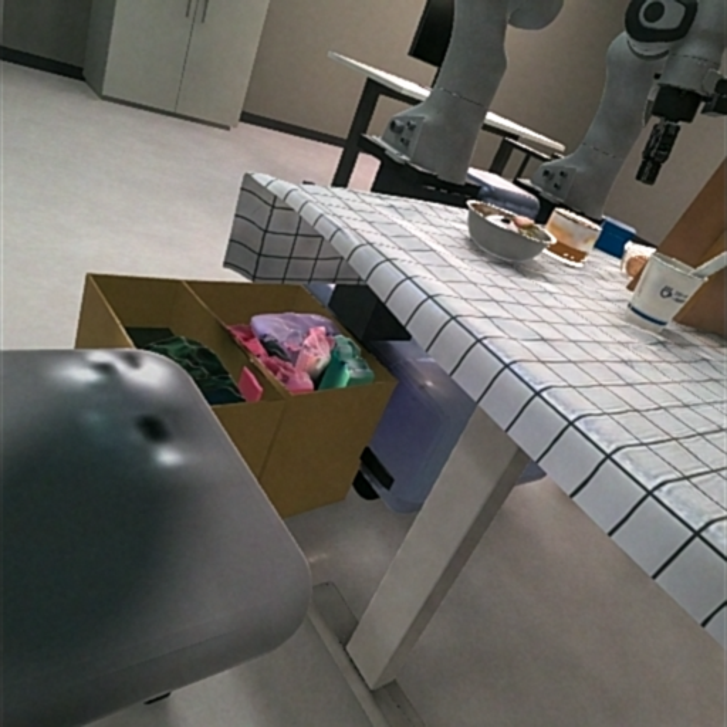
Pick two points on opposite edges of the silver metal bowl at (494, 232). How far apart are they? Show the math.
Real size ≈ 11.0 cm
Edges: (467, 216), (540, 252)
Size in the image = √((540 − 467)² + (252 − 216)²) = 81 px
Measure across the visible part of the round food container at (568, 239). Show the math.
Real size ≈ 7.9 cm
Edges: (548, 222), (593, 245)
Size in the image = √((593 − 548)² + (245 − 222)²) = 51 px
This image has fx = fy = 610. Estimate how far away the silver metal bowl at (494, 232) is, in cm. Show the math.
Distance = focal length × real size ÷ size in the image = 610 × 11.0 ÷ 81 = 82.8 cm
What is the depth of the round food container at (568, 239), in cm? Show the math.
Distance = focal length × real size ÷ size in the image = 610 × 7.9 ÷ 51 = 94.5 cm
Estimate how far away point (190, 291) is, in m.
1.221
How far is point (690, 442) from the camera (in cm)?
51.3
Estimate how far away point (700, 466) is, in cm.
47.8
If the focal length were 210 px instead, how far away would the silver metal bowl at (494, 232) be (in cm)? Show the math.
Distance = focal length × real size ÷ size in the image = 210 × 11.0 ÷ 81 = 28.5 cm
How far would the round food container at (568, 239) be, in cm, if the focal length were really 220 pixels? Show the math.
Distance = focal length × real size ÷ size in the image = 220 × 7.9 ÷ 51 = 34.1 cm
